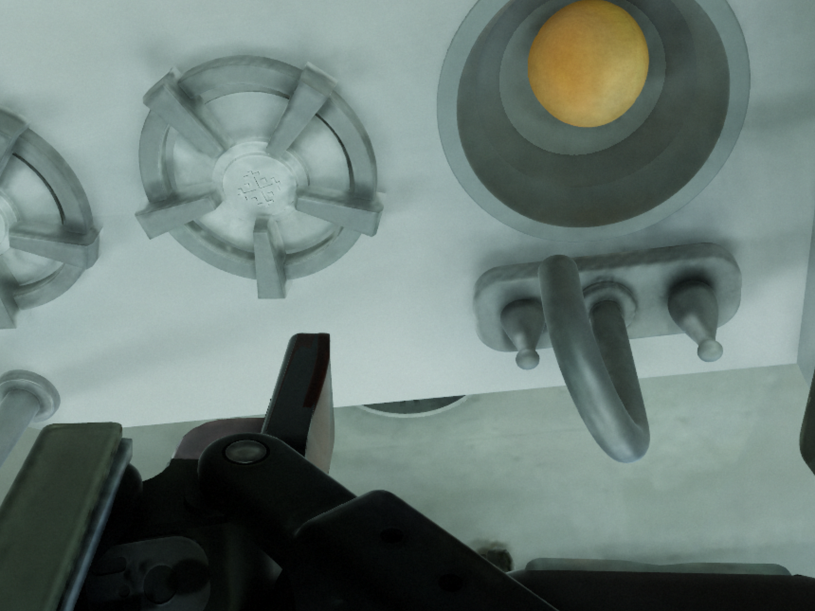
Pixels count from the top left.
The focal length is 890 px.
| the spot at pixel column 623, row 234 camera range | 51.7 cm |
| the orange-yellow ball @ column 575, row 57 from gripper fingertips | 32.0 cm |
| required lateral move for the toy tap knob @ column 692, row 296 | Right |
| the spot at pixel column 623, row 234 left/right of gripper | Right |
| distance, fingertips to the spot at pixel column 481, row 95 | 36.5 cm |
